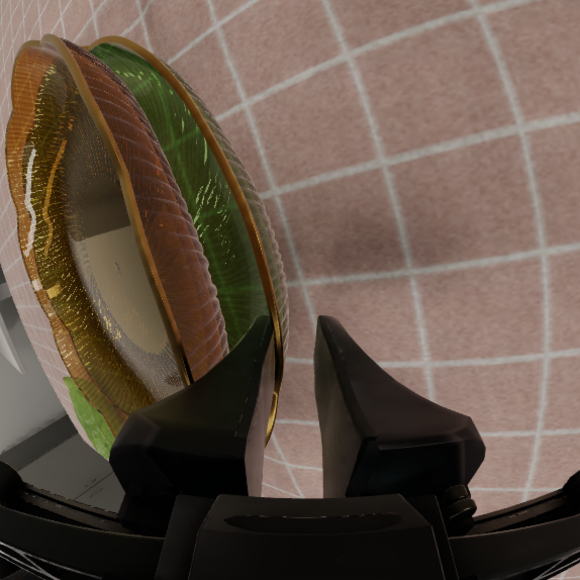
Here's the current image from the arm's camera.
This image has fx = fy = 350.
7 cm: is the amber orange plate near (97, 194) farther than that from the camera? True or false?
true
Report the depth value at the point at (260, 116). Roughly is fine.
12 cm
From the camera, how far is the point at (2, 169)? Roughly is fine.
34 cm
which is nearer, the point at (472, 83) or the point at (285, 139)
the point at (472, 83)
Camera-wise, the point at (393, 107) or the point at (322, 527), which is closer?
the point at (322, 527)
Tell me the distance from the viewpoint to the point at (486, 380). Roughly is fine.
12 cm
